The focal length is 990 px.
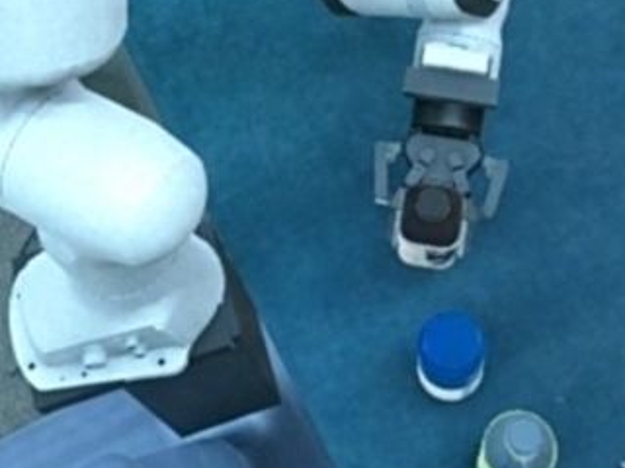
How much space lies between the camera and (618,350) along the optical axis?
104.2cm

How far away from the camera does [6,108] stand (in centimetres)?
73.9

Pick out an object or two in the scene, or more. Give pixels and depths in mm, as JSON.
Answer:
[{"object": "dark brown bottle", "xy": [436, 242], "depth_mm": 895}]

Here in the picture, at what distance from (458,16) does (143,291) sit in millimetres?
391

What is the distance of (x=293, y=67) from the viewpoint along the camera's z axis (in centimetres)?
121.4

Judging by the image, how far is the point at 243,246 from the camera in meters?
1.134

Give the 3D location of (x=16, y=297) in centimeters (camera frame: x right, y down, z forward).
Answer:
(-31.1, 6.4, 111.3)

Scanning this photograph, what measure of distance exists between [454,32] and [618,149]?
0.290m

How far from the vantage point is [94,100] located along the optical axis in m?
0.769

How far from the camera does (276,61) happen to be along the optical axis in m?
1.220

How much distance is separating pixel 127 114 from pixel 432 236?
0.953ft

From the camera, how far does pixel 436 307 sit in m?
1.082

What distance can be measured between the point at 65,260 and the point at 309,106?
1.386ft

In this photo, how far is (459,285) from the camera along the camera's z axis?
1.088 metres

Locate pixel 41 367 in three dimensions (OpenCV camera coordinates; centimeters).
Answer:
(-27.4, 13.3, 107.9)
